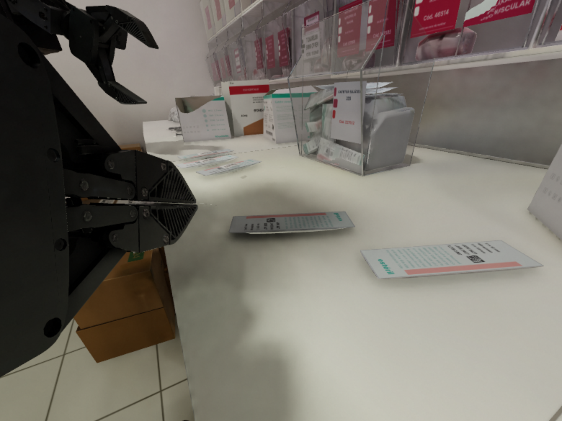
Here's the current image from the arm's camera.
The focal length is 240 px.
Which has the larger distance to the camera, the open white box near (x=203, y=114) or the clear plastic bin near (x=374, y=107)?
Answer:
open white box
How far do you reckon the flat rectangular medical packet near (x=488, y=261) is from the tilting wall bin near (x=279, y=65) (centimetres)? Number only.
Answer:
87.5
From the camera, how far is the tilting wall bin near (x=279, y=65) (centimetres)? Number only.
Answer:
87.8
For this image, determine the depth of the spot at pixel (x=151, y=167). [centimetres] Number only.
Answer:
13.4
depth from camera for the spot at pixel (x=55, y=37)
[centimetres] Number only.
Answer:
56.0
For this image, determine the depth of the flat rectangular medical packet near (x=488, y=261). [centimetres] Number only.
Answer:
18.3
